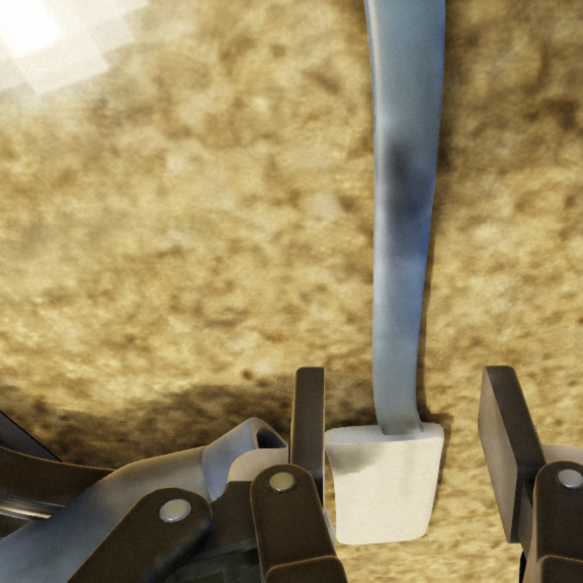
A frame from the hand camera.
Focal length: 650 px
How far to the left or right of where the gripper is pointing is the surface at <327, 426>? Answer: Should be 0.9 inches to the left.
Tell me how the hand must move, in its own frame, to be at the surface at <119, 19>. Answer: Shift 2.7 inches to the left, 3.4 inches up and 1.2 inches forward.
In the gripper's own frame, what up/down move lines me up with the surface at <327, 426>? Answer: Move 2.8 inches down.
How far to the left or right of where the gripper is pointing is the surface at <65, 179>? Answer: Should be 3.7 inches to the left.
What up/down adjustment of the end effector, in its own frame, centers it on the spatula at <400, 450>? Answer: Target offset 3.0 inches down.
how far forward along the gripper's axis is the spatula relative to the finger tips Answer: Around 2.6 inches forward.
